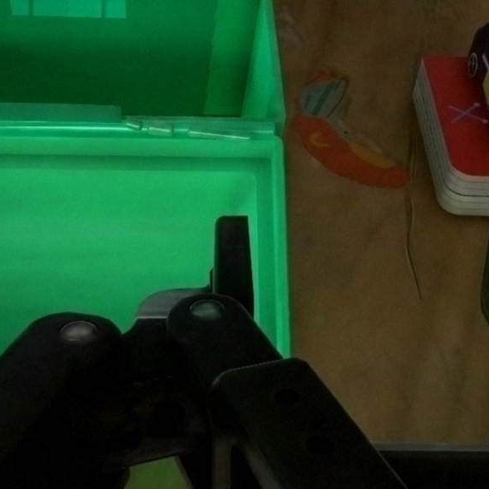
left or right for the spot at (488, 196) Hmm, right.
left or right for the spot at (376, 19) Hmm, right.
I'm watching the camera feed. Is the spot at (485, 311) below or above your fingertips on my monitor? The spot at (485, 311) appears below the fingertips in the image.
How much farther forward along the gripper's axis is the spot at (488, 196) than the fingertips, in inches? Still 4.6 inches.
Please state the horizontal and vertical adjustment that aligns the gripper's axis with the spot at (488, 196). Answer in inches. Go 2.5 inches to the right and 1.4 inches down.
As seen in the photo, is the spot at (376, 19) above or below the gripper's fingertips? The spot at (376, 19) appears above the gripper's fingertips in the photo.
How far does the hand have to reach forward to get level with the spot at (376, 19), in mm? 236 millimetres from the fingertips.
